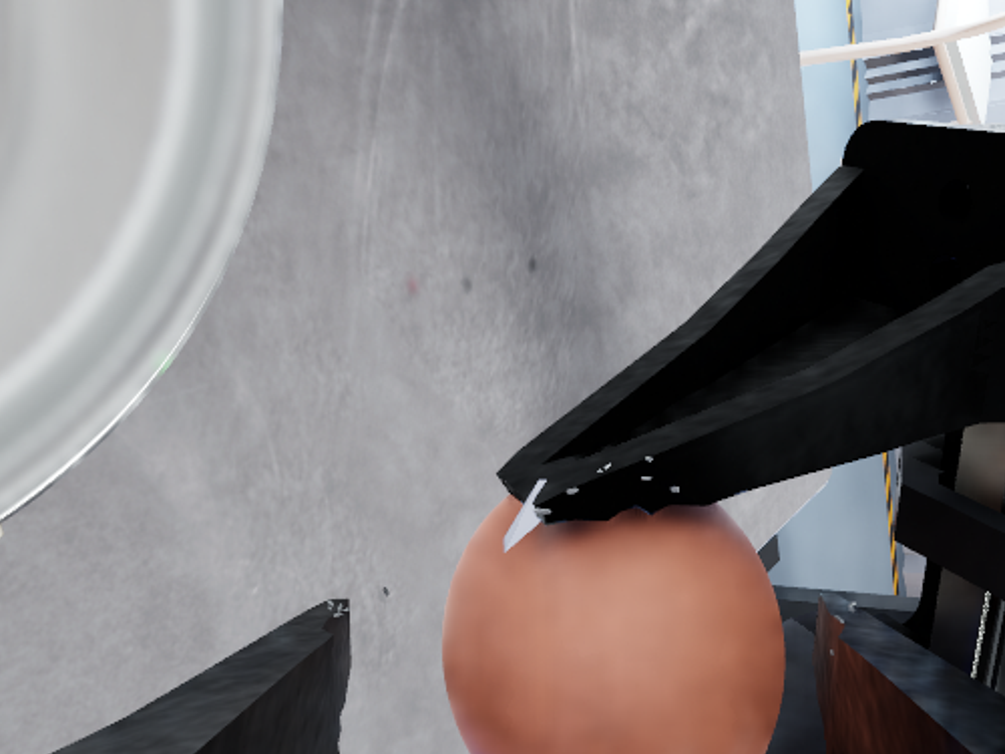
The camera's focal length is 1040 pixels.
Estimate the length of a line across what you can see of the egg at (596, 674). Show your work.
Physical span: about 3.8 cm
Opposite edges: (442, 668), (783, 682)
Span in the image = sqrt((783 - 442)^2 + (682 - 668)^2) = 341 px
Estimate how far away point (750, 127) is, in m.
0.725
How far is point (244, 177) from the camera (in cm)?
20.3
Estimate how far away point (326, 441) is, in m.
0.397
